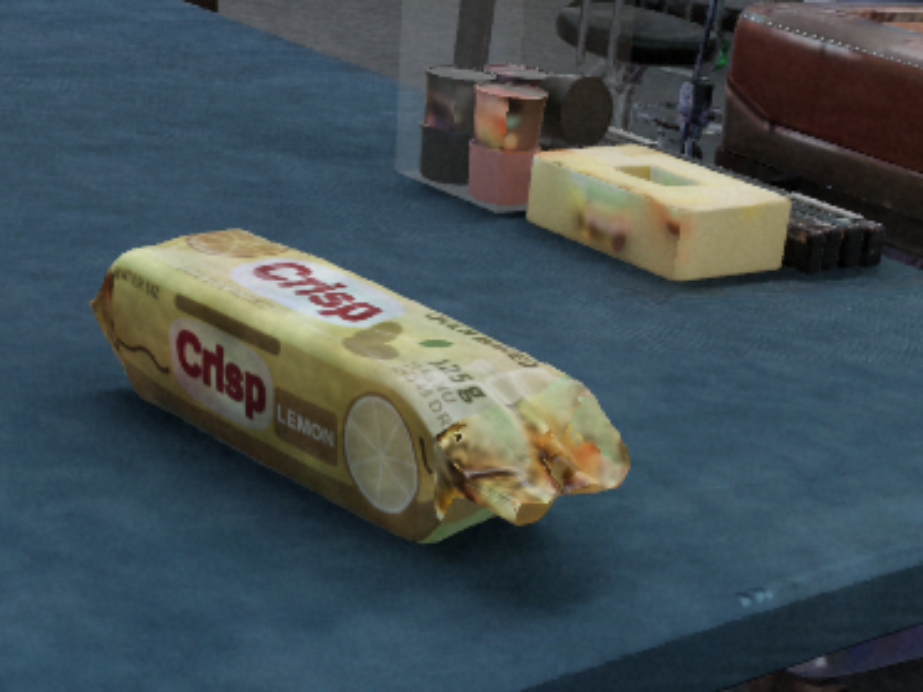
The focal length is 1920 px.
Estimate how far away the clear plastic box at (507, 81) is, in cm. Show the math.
Real span ≈ 11.4 cm
Edges: (399, 77), (627, 87)
Span in the image = √((627 - 399)² + (87 - 77)²) = 228 px
Depth = focal length × real span / span in the image = 1920 × 11.4 / 228 = 96.0 cm
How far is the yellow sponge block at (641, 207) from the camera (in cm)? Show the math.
Real span ≈ 12.6 cm
Edges: (531, 168), (781, 257)
Span in the image = √((781 - 531)² + (257 - 168)²) = 265 px
Depth = focal length × real span / span in the image = 1920 × 12.6 / 265 = 91.3 cm
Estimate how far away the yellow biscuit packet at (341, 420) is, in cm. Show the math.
Real span ≈ 6.9 cm
Edges: (310, 489), (401, 295)
Span in the image = √((401 - 310)² + (489 - 295)²) = 214 px
Depth = focal length × real span / span in the image = 1920 × 6.9 / 214 = 61.9 cm
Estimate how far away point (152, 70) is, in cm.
115.6
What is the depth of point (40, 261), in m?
0.773
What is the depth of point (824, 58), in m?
1.600
